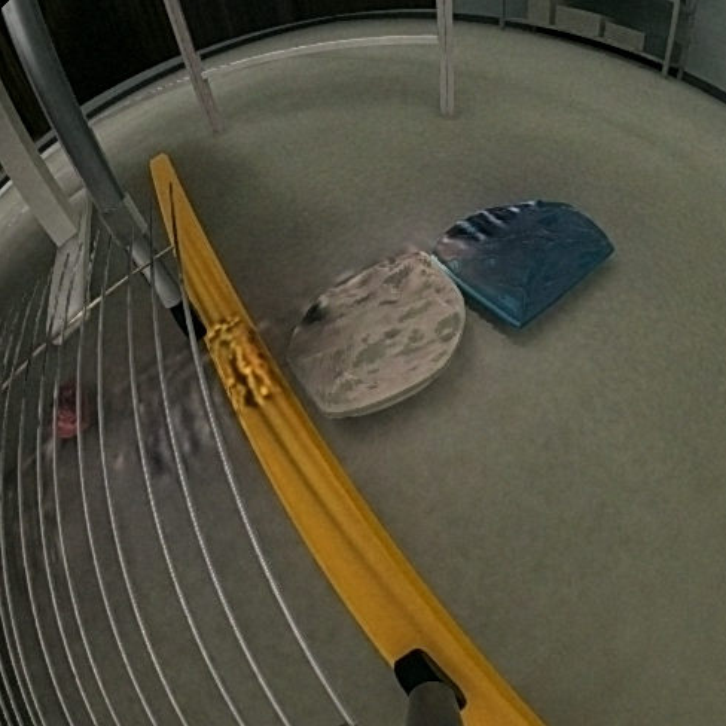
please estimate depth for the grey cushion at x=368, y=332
21.5 cm
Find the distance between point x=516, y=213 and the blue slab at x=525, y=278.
8.8 cm
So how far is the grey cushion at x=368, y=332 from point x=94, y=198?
20.9 cm
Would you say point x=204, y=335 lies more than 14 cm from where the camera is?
yes
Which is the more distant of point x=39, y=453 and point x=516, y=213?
point x=516, y=213
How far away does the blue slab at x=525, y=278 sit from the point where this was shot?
25.6 cm
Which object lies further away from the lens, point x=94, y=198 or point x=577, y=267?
point x=577, y=267
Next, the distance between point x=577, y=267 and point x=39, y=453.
38.4 cm
